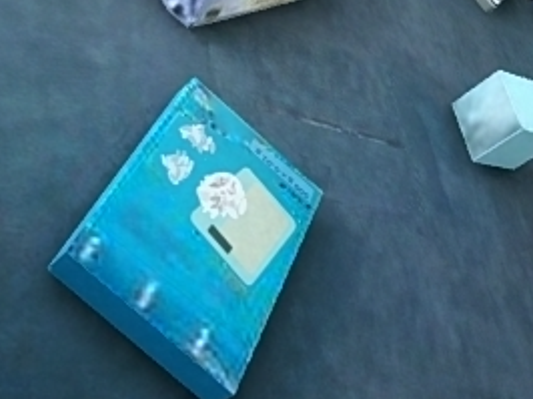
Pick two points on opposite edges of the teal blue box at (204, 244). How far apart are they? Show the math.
Actual span ~ 13.1 cm
Edges: (118, 172), (274, 302)
Span in the image = sqrt((274 - 118)**2 + (302 - 172)**2) = 203 px
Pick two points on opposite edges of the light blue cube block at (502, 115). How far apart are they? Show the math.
Actual span ~ 10.0 cm
Edges: (487, 78), (523, 162)
Span in the image = sqrt((523 - 487)**2 + (162 - 78)**2) = 91 px
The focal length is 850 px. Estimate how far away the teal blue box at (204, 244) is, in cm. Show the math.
Distance = focal length * actual span / span in the image = 850 * 13.1 / 203 = 54.9 cm
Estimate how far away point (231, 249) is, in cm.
55.9
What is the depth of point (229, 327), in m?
0.526
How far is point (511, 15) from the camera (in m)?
1.123
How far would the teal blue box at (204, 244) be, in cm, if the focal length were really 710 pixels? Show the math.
Distance = focal length * actual span / span in the image = 710 * 13.1 / 203 = 45.8 cm
